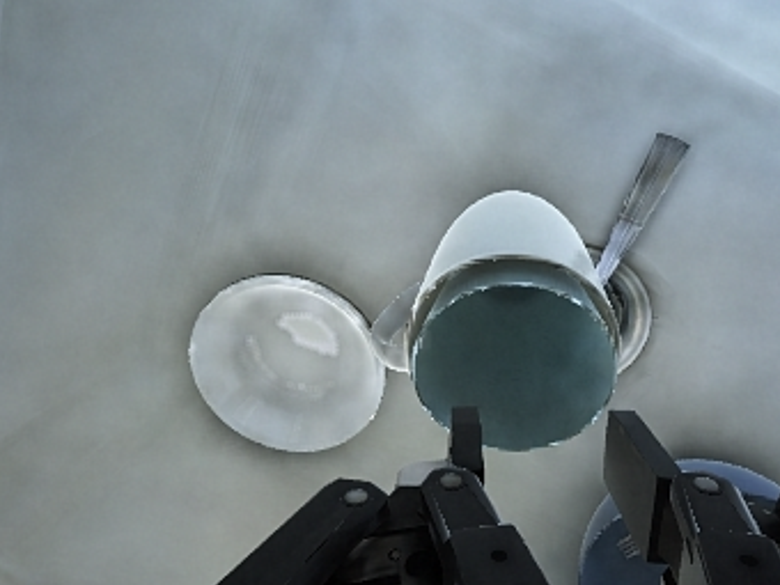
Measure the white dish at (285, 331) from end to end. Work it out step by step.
Real size ≈ 13.7 cm
Opposite edges: (197, 316), (378, 407)
Size in the image = √((378 − 197)² + (407 − 316)²) = 203 px
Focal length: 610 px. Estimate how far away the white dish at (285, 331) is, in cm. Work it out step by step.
Depth = focal length × real size ÷ size in the image = 610 × 13.7 ÷ 203 = 41.2 cm
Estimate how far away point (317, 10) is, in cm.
35.2
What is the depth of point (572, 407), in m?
0.288
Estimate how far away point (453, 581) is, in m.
0.096
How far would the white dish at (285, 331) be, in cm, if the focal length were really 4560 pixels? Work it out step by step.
Depth = focal length × real size ÷ size in the image = 4560 × 13.7 ÷ 203 = 307.7 cm
